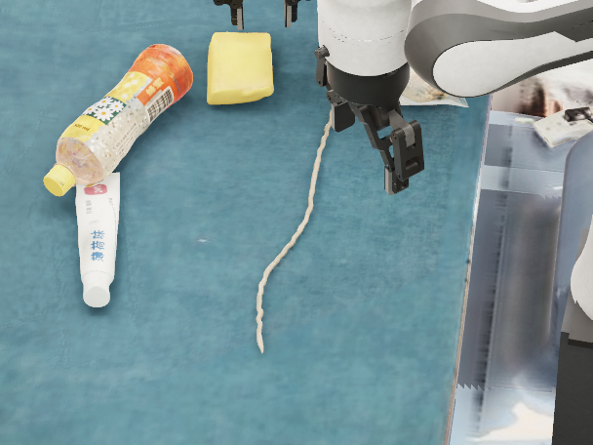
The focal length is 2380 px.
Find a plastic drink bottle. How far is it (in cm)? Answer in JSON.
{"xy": [89, 158], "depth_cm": 258.0}
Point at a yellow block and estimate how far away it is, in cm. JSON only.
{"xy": [243, 72], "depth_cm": 268.7}
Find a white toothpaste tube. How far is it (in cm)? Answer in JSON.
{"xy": [91, 204], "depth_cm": 258.8}
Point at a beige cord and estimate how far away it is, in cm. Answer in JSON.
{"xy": [260, 285], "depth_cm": 251.4}
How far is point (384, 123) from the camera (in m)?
2.143
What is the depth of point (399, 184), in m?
2.190
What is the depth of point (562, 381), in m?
2.523
